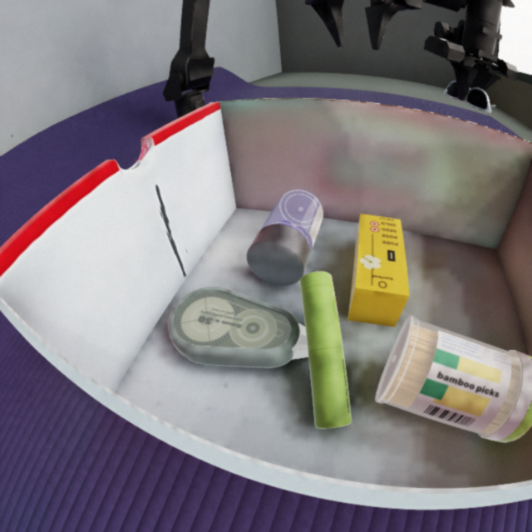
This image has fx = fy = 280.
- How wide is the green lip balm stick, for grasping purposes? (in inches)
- 0.7 inches
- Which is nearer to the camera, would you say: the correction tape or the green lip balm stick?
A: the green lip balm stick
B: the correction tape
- A
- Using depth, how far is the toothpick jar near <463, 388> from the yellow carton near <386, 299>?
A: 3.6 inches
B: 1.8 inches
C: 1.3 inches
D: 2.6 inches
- D
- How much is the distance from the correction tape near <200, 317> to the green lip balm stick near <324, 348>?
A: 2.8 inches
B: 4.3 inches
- A
